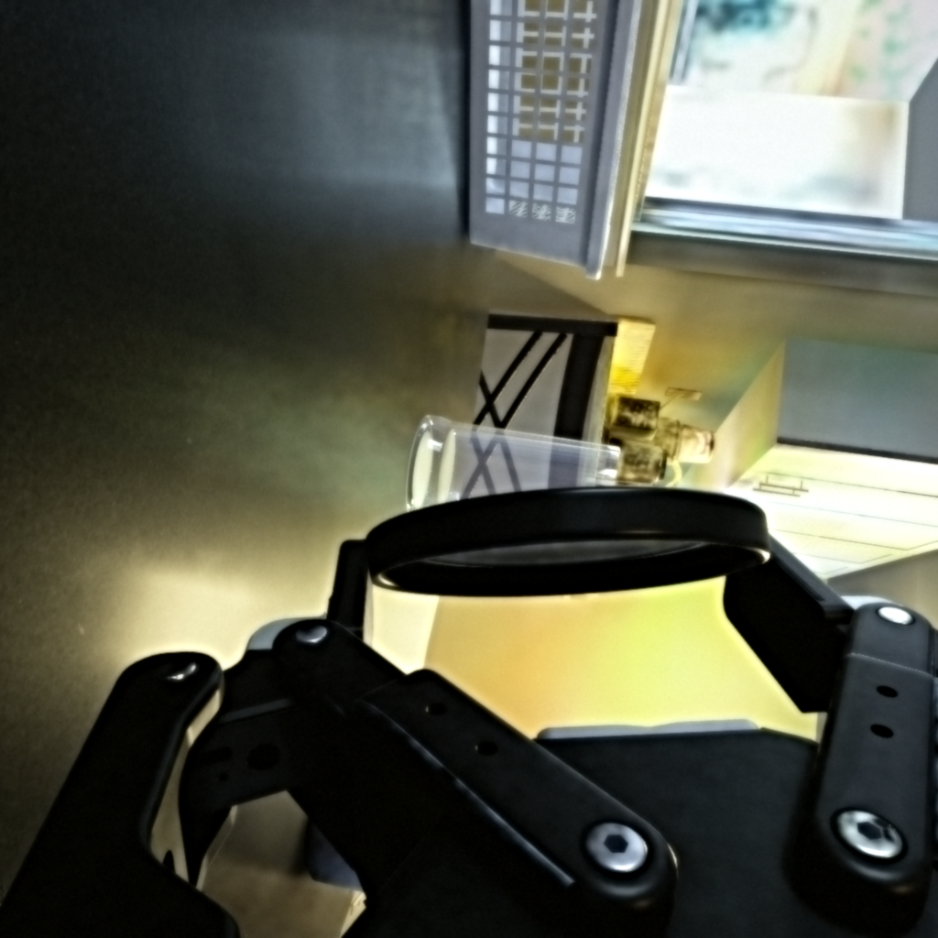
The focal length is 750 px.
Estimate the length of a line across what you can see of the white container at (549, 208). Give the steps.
Real size ≈ 18.0 cm
Opposite edges: (546, 259), (553, 12)
Apparent size = √((553 - 546)² + (259 - 12)²) = 247 px
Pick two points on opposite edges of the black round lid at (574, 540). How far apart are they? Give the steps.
Real size ≈ 7.2 cm
Opposite edges: (366, 552), (768, 530)
Apparent size = √((768 - 366)² + (552 - 530)²) = 403 px
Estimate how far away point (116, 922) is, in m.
0.069
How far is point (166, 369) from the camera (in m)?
0.231
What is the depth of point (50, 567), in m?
0.192
